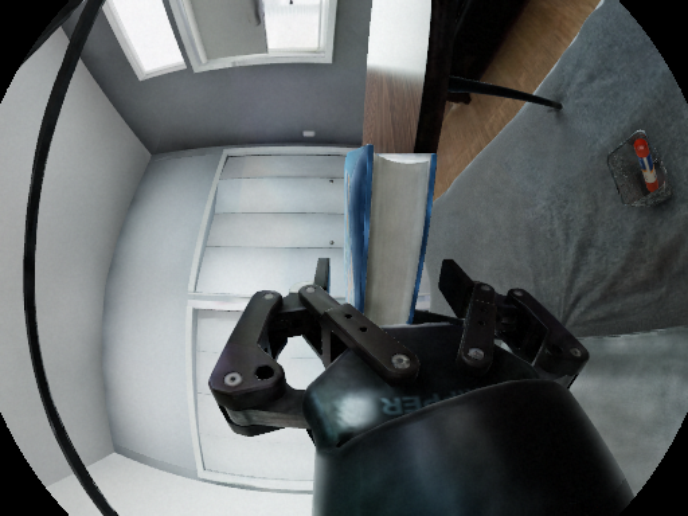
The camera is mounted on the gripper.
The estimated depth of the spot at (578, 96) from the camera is 34 centimetres.
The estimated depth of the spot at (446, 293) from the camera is 15 centimetres.
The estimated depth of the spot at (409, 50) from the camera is 14 centimetres.
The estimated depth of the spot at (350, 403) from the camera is 6 centimetres.
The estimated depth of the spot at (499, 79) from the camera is 113 centimetres.
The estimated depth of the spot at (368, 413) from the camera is 6 centimetres.
